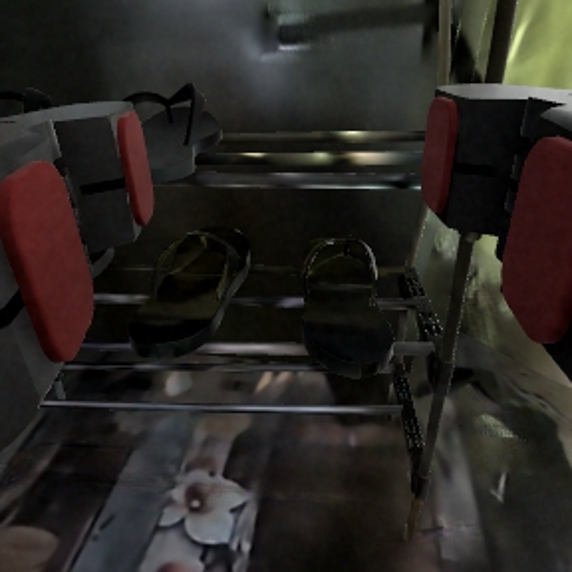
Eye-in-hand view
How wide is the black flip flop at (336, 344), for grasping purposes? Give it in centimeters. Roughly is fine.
8
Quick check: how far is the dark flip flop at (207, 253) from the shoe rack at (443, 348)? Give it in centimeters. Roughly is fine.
32
